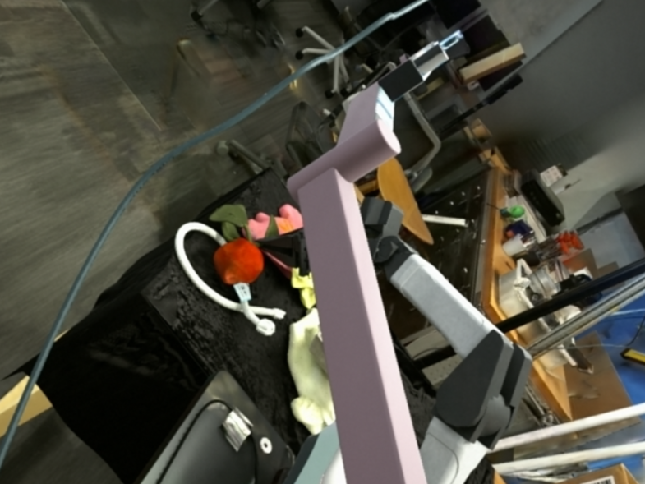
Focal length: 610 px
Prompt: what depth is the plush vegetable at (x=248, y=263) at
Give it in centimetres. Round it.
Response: 99

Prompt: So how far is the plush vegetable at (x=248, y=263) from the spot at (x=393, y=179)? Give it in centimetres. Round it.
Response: 159

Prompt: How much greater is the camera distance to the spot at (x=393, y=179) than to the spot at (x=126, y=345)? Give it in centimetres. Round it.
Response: 156

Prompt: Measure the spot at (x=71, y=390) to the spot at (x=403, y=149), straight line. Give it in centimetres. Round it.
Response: 185

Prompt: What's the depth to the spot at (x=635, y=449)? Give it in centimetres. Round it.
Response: 185

